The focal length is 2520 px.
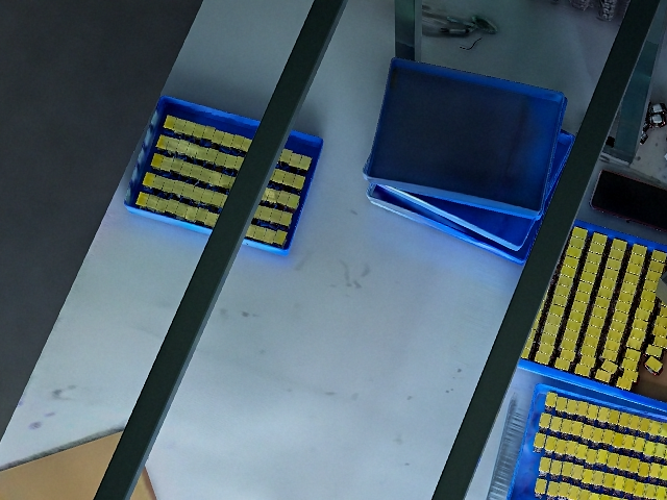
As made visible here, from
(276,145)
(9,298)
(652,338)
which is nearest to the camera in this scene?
(276,145)

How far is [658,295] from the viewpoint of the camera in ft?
14.179

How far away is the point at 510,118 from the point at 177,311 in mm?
1187

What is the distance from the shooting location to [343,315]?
452.1 centimetres

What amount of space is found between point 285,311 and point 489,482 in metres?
0.480

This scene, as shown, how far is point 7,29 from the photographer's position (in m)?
5.511

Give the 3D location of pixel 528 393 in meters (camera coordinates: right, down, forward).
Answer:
(0.347, 0.255, 4.467)

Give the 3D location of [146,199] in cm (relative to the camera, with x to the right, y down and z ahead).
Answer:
(-33.9, -9.2, 456.0)

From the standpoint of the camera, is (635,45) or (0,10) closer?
(635,45)

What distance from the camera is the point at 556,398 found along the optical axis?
4423 mm

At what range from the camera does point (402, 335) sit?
4.506 metres

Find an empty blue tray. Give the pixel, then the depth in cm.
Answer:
(420, 113), 445.7 cm

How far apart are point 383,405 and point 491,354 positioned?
1.072 metres

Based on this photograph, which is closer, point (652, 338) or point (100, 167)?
point (652, 338)

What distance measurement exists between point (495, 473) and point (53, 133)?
1490mm

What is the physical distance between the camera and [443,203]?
447.0cm

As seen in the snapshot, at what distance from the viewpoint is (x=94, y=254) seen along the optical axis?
14.989 feet

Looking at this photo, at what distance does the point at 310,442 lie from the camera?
14.590 feet
